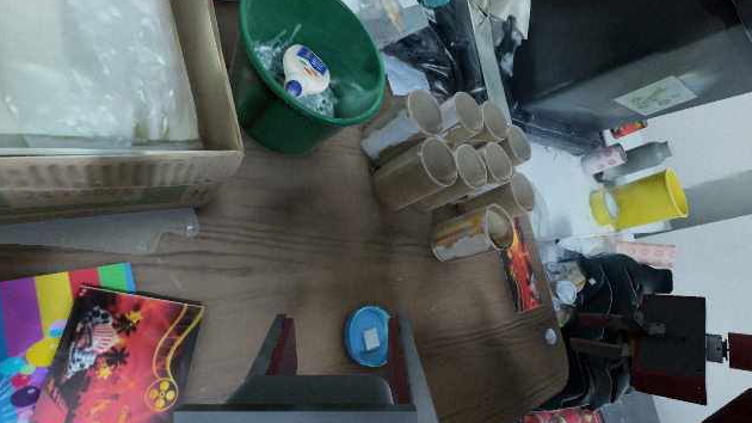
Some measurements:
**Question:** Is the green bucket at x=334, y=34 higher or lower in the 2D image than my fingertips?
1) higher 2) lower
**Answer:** 1)

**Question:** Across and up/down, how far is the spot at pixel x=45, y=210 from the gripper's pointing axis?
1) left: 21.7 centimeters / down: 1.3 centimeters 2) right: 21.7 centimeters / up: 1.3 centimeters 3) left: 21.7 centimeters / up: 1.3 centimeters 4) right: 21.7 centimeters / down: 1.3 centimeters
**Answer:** 3)

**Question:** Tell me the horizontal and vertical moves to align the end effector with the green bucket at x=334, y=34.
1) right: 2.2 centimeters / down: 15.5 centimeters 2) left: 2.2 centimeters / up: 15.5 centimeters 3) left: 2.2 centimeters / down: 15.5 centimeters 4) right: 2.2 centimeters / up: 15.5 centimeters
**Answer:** 2)

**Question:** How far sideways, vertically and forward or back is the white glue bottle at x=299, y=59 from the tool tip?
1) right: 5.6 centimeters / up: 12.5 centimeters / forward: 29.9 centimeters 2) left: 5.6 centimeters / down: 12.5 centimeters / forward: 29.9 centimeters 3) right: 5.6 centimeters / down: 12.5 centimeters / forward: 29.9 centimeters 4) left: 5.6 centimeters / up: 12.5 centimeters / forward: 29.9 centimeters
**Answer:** 4)

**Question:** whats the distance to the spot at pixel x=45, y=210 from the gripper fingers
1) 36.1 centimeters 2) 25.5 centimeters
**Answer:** 2)

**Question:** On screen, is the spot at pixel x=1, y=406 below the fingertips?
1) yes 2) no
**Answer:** 1)

